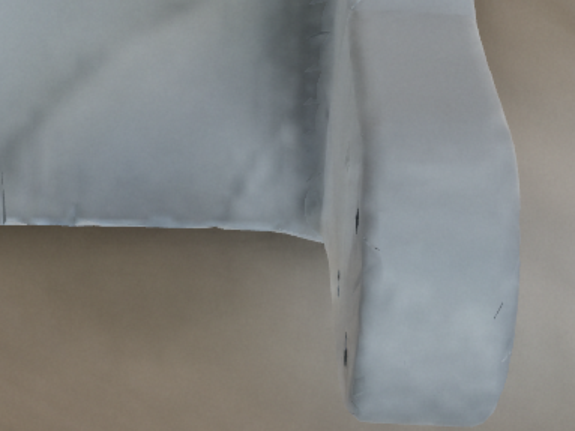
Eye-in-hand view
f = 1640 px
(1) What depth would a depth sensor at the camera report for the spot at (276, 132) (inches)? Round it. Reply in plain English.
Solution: Depth: 6 inches.
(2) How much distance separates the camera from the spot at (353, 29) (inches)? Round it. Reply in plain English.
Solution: 5 inches, roughly.
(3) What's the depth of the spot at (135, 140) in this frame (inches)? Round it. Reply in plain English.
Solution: It's about 6 inches away.
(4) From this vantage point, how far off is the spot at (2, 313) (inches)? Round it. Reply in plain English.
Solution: The depth is 7 inches.
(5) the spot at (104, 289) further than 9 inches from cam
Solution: No.
